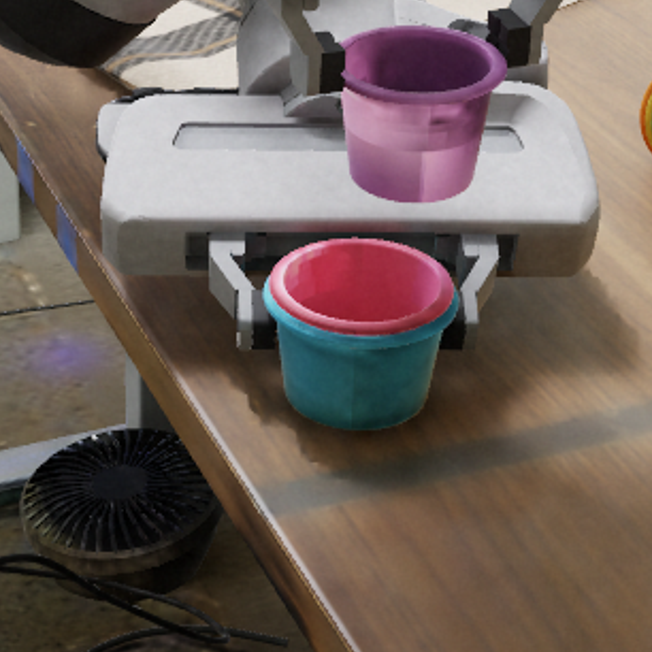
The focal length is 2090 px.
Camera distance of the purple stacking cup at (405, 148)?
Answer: 74.8 cm
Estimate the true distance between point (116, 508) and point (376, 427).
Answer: 131.4 cm
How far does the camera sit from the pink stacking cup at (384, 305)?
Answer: 83.3 cm
